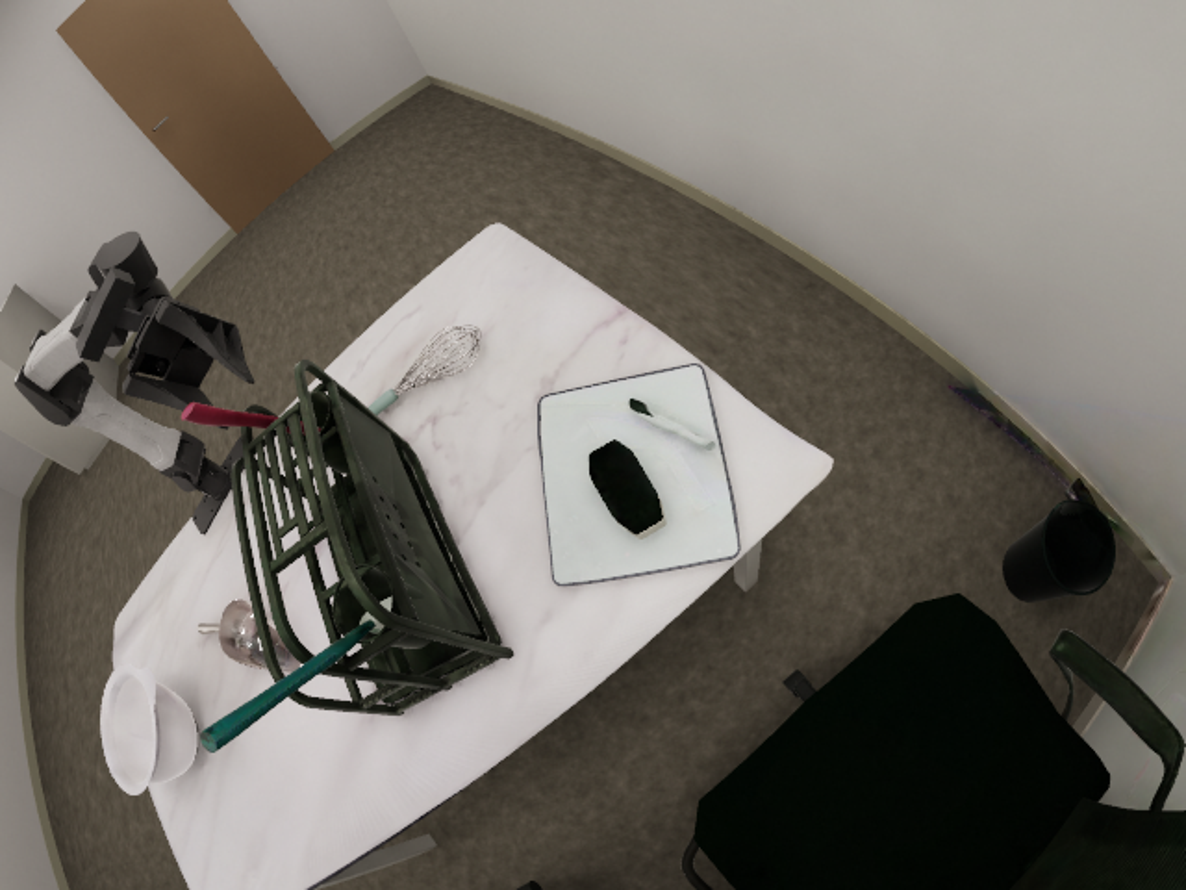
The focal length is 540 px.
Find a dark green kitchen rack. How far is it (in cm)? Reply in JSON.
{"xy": [416, 531], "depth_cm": 57.6}
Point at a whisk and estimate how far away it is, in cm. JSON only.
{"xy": [388, 397], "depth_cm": 77.0}
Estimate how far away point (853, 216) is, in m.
1.214
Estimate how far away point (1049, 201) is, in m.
0.675
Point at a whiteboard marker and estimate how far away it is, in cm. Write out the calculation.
Location: (640, 412)
Edge pixels: (628, 403), (713, 450)
Size in the image = √((713 − 628)² + (450 − 403)²) = 97 px
Actual size ≈ 11.9 cm
Depth = focal length × actual size ÷ size in the image = 540 × 11.9 ÷ 97 = 66.2 cm
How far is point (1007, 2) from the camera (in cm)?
46.1
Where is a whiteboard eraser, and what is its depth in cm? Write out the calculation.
Location: (623, 503)
Edge pixels: (600, 447), (651, 533)
Size in the image = √((651 − 600)² + (533 − 447)²) = 100 px
Actual size ≈ 11.9 cm
Depth = focal length × actual size ÷ size in the image = 540 × 11.9 ÷ 100 = 64.3 cm
